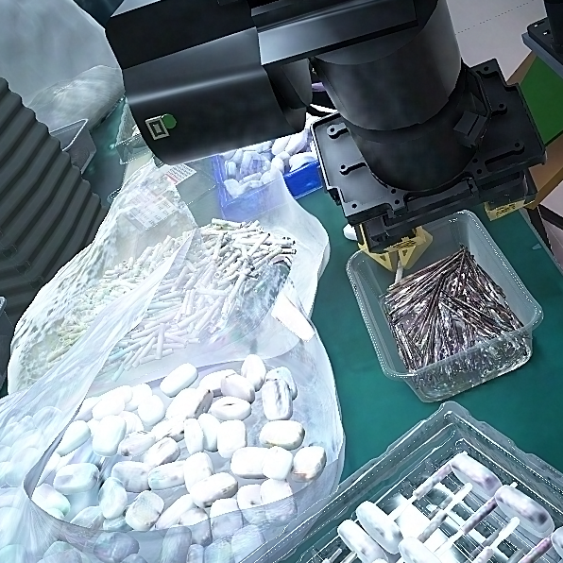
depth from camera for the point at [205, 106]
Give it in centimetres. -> 31.3 centimetres
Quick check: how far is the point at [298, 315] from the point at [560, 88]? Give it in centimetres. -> 104.5 centimetres
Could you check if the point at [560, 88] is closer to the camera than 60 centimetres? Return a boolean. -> false
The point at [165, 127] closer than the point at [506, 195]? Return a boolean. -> true
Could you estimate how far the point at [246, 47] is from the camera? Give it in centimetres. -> 30.4 centimetres
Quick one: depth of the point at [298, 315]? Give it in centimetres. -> 64.3 centimetres
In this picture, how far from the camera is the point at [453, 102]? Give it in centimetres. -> 33.3 centimetres
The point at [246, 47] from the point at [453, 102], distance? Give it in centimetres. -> 9.1 centimetres
